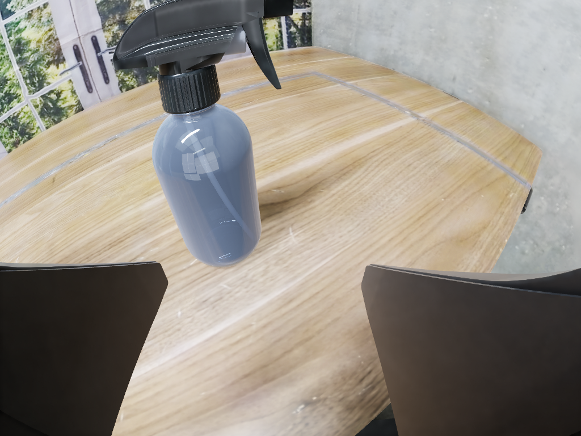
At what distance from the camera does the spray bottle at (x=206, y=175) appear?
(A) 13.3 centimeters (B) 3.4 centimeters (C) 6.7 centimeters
A
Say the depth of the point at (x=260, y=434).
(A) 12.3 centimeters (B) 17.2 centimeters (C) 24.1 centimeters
A
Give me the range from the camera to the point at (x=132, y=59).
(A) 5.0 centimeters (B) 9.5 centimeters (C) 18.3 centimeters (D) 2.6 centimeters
B
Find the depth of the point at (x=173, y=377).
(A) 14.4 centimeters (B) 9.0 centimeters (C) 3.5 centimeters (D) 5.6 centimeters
A
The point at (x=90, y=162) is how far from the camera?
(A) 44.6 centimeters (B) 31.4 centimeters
B
